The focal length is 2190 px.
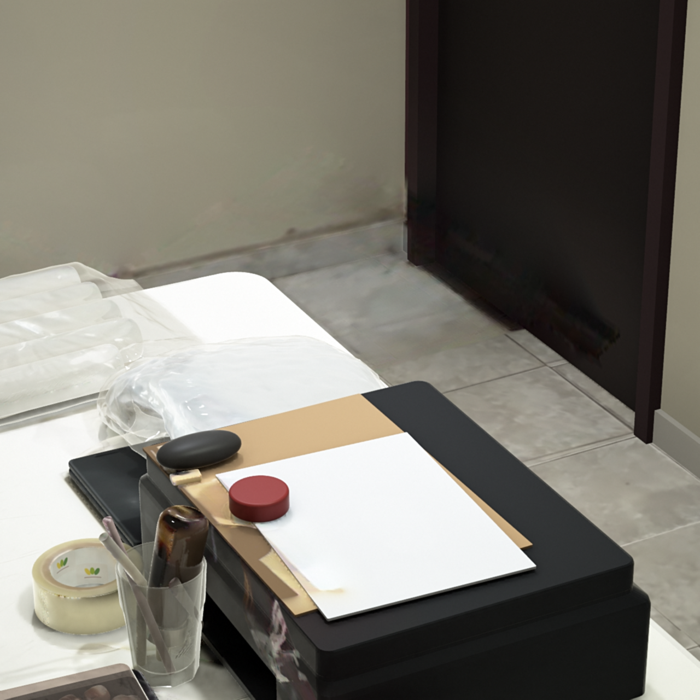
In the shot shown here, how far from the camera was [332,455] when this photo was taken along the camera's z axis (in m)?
2.208

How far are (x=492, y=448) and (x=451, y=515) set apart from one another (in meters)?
0.151

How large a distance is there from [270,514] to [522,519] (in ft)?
0.794

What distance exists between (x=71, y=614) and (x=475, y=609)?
1.485 ft

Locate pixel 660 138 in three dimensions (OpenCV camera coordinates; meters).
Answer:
(0.539, -0.368, 3.806)

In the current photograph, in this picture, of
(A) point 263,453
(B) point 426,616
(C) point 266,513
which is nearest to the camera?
(B) point 426,616

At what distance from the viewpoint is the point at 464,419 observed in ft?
7.507

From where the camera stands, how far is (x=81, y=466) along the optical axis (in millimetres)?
2470

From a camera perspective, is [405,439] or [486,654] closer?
[486,654]

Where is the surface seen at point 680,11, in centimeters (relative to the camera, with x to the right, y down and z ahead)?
(55.6, -57.0, 369.6)

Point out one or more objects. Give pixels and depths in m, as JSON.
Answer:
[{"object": "black ellipsoid", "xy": [212, 442], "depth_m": 2.186}, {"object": "short red cylinder", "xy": [273, 497], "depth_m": 2.093}]

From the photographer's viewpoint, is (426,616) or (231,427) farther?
(231,427)

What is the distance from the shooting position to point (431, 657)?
1966 mm

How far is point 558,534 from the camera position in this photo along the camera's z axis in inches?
82.04

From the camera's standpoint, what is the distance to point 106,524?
6.648 feet

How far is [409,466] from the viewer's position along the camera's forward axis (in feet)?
7.175

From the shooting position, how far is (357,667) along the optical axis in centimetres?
193.2

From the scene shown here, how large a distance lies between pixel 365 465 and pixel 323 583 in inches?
8.60
